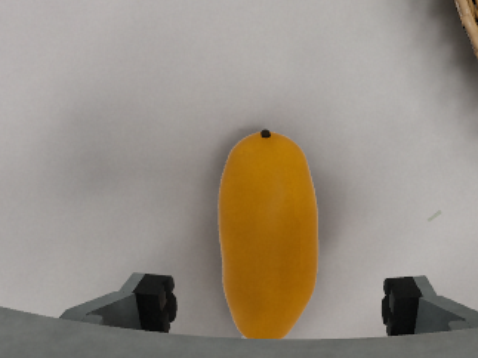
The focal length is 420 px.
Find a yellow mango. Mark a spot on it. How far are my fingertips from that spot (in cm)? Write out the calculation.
Where the fingertips would meet: pixel (277, 294), depth: about 14.3 cm
Yellow mango: pixel (259, 256), depth: about 20.2 cm
Ahead = object depth - fingertip depth = 20.2 - 14.3 = 5.9 cm
Right of the fingertips: about -1.2 cm
Down from the fingertips: about 0.2 cm
Distance = sqrt(ahead^2 + right^2 + down^2) = sqrt(5.9^2 + (-1.2)^2 + 0.2^2) = 6.0 cm
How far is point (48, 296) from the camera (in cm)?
25.6
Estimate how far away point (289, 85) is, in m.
0.233
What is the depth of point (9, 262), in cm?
25.1
